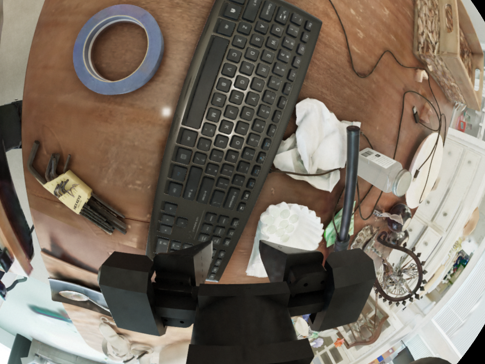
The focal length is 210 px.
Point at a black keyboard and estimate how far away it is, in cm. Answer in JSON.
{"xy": [267, 50], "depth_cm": 21.2}
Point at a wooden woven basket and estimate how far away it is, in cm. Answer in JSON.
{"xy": [429, 57], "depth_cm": 23.1}
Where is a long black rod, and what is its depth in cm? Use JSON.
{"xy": [354, 139], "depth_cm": 23.8}
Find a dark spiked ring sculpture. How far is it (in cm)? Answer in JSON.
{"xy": [360, 239], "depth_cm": 41.3}
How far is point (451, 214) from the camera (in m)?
0.816
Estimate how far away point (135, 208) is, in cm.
28.3
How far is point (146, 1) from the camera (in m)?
0.177
